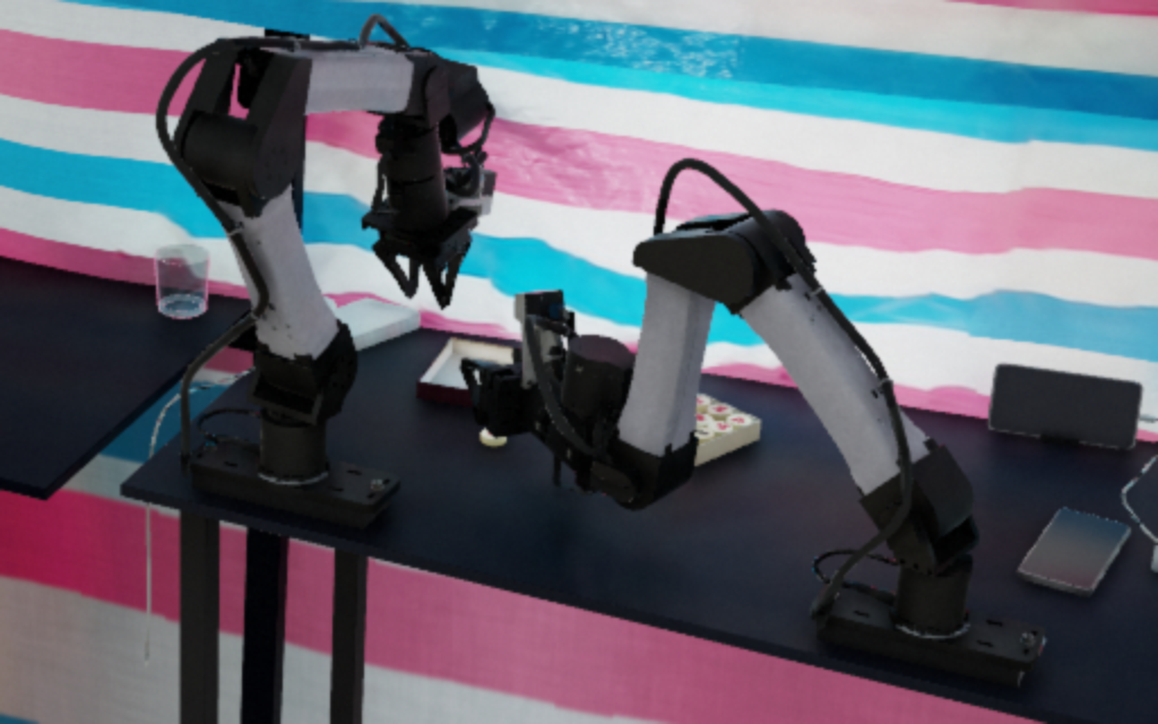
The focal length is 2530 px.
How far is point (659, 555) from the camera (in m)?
2.352
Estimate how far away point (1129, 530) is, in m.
2.446
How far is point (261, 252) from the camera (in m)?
2.232
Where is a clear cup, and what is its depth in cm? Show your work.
Position in the image: (175, 272)
Edges: (156, 281), (207, 281)
Apparent span = 207 - 156 = 51 px
True span ≈ 5.5 cm
Distance from the camera = focal length × true span / apparent span = 2530 × 5.5 / 51 = 272.8 cm
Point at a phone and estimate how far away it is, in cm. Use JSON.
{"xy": [1084, 559], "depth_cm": 238.0}
